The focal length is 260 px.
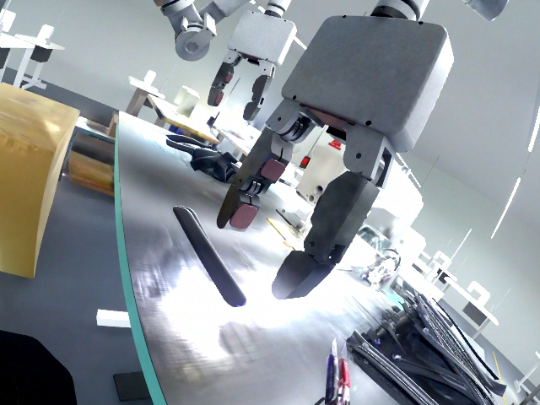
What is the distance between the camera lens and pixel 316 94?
0.773 ft

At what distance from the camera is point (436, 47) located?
15.6 cm

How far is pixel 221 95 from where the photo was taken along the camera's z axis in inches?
26.10

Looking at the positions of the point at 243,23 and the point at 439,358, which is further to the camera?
the point at 243,23

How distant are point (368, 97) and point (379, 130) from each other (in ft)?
0.11

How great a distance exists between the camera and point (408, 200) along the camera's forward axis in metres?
0.73

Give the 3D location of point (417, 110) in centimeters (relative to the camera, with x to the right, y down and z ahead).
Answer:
(11.6, -7.3, 17.2)

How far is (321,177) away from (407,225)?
1.670 ft

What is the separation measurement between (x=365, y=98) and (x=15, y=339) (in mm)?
966

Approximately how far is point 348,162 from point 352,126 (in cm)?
3.2

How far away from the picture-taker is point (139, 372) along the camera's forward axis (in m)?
0.79

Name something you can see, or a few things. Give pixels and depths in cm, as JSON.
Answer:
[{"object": "dark fabric strip", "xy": [203, 245], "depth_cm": 31.9}]

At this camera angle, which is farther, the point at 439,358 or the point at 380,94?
the point at 439,358

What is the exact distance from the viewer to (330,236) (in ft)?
0.65

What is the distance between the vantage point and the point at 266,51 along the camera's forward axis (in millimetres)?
580

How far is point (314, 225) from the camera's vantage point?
0.686ft

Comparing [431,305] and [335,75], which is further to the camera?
[431,305]

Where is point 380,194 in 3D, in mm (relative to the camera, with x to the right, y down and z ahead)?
(276, -20, 607)
